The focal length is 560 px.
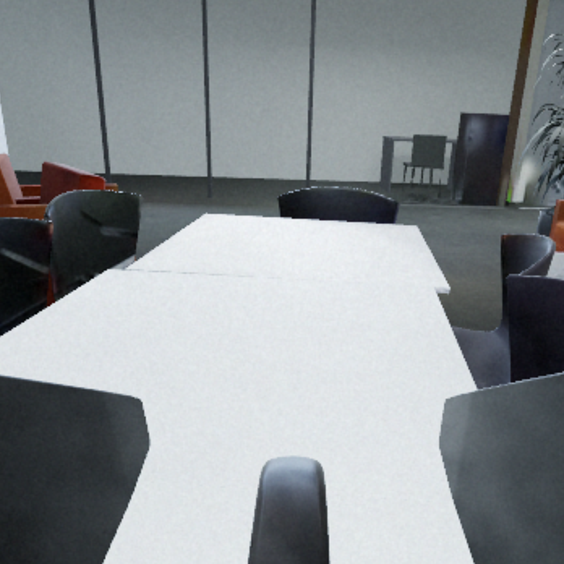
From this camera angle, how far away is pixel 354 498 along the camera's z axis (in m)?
0.55

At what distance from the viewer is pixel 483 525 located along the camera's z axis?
0.251 ft

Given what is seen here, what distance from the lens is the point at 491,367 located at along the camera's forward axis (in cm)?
146.8

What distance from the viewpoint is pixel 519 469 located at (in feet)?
0.21

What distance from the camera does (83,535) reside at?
79 millimetres

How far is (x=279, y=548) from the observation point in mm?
109

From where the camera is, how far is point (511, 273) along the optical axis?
160.6cm

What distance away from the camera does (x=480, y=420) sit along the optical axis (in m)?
0.08

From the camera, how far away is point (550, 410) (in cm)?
5.6
